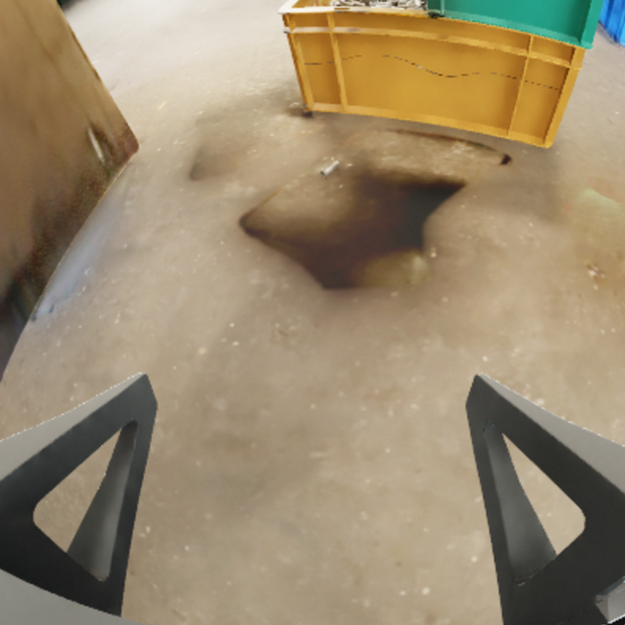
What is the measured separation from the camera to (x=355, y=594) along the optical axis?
27.5cm

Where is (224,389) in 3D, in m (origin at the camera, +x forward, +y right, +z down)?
(0.379, -0.091, 0.080)

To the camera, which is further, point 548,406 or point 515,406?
point 548,406

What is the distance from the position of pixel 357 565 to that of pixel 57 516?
360 mm

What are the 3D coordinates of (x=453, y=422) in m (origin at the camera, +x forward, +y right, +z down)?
(0.326, 0.132, 0.104)

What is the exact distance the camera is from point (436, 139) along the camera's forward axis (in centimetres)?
47.1

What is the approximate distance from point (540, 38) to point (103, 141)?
64.8cm

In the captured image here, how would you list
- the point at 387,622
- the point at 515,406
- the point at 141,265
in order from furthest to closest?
the point at 141,265 → the point at 387,622 → the point at 515,406

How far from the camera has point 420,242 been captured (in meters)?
0.41

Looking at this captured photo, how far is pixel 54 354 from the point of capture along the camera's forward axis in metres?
0.44

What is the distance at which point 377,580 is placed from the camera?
0.28m

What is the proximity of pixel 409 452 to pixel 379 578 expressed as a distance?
0.12 metres

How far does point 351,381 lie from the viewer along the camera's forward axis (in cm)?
36.0

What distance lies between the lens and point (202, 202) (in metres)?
0.49

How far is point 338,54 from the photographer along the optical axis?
0.43 m

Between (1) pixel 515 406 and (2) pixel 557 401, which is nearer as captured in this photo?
(1) pixel 515 406

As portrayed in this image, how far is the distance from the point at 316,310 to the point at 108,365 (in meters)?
0.27
